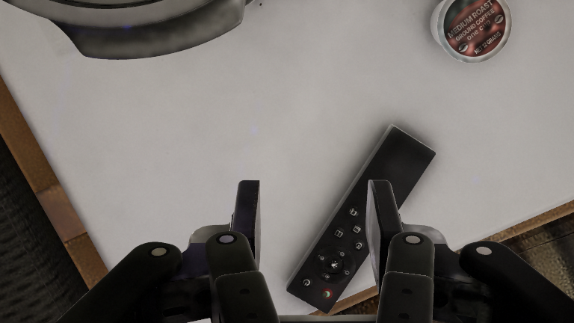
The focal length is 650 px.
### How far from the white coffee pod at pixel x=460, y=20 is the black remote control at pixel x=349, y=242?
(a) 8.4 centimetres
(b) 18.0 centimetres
b

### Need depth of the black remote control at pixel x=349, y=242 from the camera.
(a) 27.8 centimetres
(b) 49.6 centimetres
b

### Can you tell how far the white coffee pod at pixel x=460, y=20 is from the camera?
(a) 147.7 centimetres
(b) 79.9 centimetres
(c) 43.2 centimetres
c

